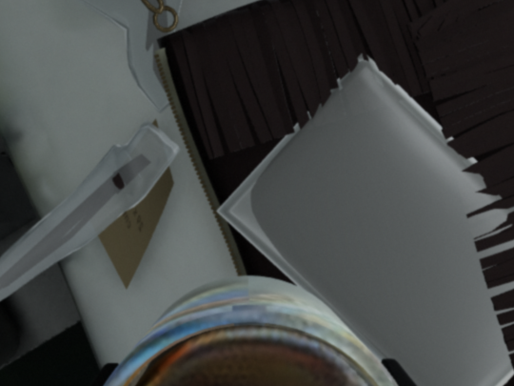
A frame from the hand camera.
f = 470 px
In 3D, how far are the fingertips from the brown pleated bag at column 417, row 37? 17.2 cm.
